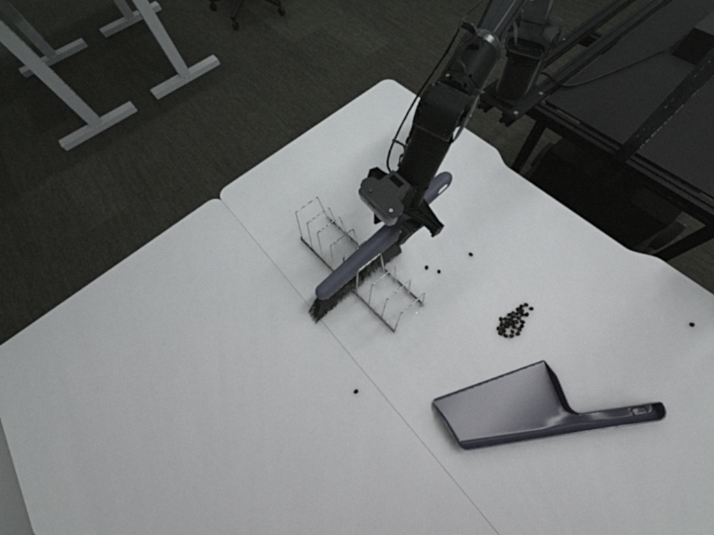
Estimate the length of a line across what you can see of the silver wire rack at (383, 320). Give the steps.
Real size ≈ 8.5 cm
Edges: (370, 309), (398, 280)
Size in pixels = sqrt((398 - 370)^2 + (309 - 280)^2) = 40 px
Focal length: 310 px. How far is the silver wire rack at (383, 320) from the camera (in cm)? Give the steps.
Depth = focal length * real size / size in pixels = 310 * 8.5 / 40 = 65.9 cm
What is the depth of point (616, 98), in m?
0.792
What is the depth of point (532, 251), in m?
0.658
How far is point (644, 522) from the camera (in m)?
0.470
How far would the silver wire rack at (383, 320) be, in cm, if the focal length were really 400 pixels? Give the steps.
Depth = focal length * real size / size in pixels = 400 * 8.5 / 40 = 85.0 cm
